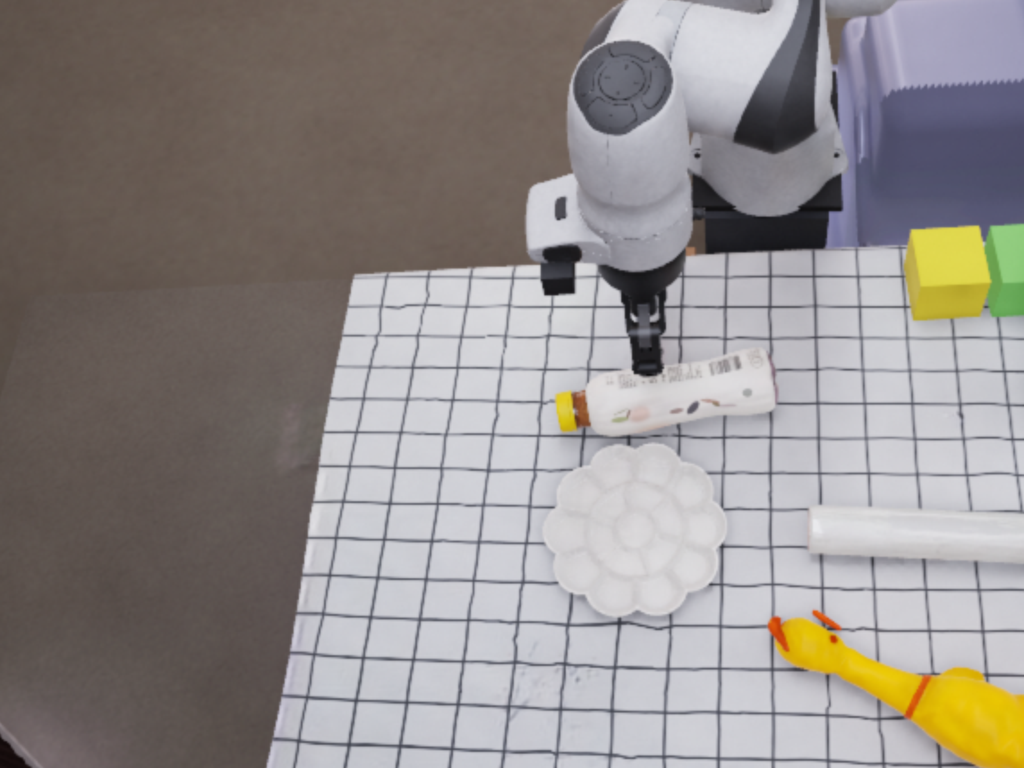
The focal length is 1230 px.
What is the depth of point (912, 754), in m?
1.069
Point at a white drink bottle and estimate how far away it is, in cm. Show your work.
Pixel: (688, 389)
Opposite edges: (572, 410), (774, 377)
Size in the image = sqrt((774 - 572)^2 + (410 - 377)^2) = 205 px
Real size ≈ 20.3 cm
Distance from the camera = focal length * real size / size in the image = 1230 * 20.3 / 205 = 121.8 cm
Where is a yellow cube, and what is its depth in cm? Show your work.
Pixel: (944, 253)
Opposite edges: (944, 227), (950, 318)
Size in the image = sqrt((950 - 944)^2 + (318 - 227)^2) = 91 px
Real size ≈ 9.7 cm
Distance from the camera = focal length * real size / size in the image = 1230 * 9.7 / 91 = 131.1 cm
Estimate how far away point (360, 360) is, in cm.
133.1
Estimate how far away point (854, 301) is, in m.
1.320
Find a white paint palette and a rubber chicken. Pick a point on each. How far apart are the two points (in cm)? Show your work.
White paint palette: at (627, 539), depth ≈ 119.4 cm
Rubber chicken: at (964, 709), depth ≈ 103.0 cm
Difference in the image plane ≈ 30.0 cm
Depth difference = 119.4 - 103.0 = 16.4 cm
Total distance = sqrt(difference in the image plane^2 + depth difference^2) = sqrt(30.0^2 + 16.4^2) = 34.2 cm
